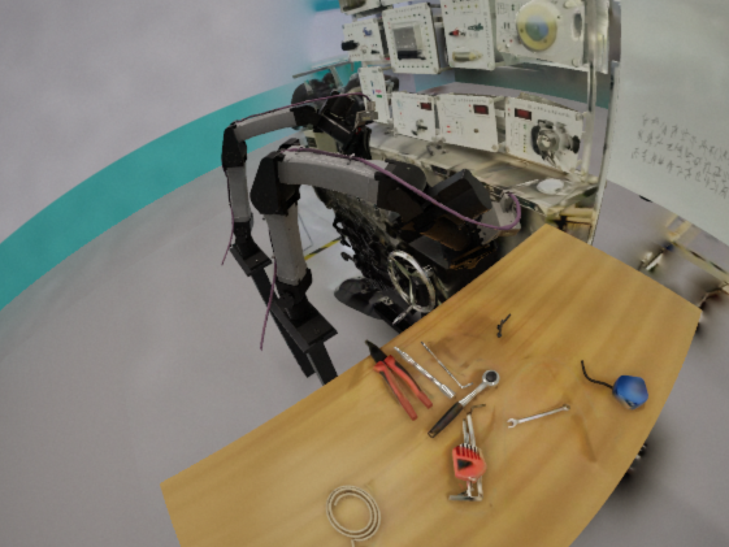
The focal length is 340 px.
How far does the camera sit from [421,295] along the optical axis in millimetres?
1048

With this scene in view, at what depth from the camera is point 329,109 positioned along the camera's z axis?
2.933 feet

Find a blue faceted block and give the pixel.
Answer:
(628, 391)

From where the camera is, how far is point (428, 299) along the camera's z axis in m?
1.022

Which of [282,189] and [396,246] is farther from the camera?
[396,246]

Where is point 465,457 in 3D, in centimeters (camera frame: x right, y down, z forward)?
(17.8, 32.0, 51.8)

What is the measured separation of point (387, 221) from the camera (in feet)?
3.069

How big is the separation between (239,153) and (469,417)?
2.934 ft

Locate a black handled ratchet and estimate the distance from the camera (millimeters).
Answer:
(490, 377), 627 millimeters

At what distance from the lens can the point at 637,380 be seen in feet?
1.692

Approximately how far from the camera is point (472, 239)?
583 mm

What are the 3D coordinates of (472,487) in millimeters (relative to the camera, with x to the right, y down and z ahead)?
(186, 363, 481)

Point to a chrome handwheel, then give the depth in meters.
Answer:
[415,279], 0.886 meters

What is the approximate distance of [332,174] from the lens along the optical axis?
53.4 centimetres

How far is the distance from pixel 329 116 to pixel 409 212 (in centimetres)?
55.3

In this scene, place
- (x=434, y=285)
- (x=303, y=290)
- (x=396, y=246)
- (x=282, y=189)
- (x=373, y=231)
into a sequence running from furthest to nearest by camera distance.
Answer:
(x=373, y=231), (x=396, y=246), (x=434, y=285), (x=303, y=290), (x=282, y=189)

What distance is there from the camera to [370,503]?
49.3 centimetres

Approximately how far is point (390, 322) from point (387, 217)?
0.898 meters

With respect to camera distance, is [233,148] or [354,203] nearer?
[233,148]

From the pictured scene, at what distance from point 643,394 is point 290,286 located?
2.634 feet
